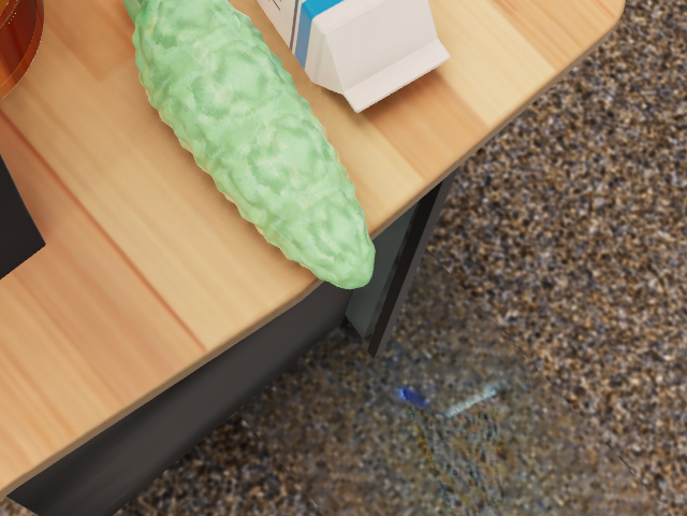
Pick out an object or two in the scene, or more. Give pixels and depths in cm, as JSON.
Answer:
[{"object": "green bumpy vegetable", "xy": [287, 178], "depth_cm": 34.6}]

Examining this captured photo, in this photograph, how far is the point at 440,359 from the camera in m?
0.92

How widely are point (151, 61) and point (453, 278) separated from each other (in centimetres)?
60.2

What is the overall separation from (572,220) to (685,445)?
19.1 cm

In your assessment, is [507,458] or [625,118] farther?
[625,118]

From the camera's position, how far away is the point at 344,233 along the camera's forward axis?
34.8cm

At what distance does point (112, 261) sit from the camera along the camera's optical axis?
37.0 centimetres

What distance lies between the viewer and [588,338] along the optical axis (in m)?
0.93

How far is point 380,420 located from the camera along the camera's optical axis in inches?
35.38

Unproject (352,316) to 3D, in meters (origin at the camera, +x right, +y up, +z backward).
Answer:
(0.007, -0.043, -0.895)

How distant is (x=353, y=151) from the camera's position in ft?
1.27

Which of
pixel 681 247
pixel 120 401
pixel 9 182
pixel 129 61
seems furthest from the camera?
pixel 681 247

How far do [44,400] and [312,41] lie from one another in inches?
5.26

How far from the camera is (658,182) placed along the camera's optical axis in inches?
38.37

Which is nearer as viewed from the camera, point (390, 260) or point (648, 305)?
point (390, 260)

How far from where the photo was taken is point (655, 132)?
987 mm

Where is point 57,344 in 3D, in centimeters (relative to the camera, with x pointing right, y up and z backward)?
(-8.5, -2.6, -36.1)

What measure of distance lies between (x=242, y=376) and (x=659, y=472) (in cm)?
33.6
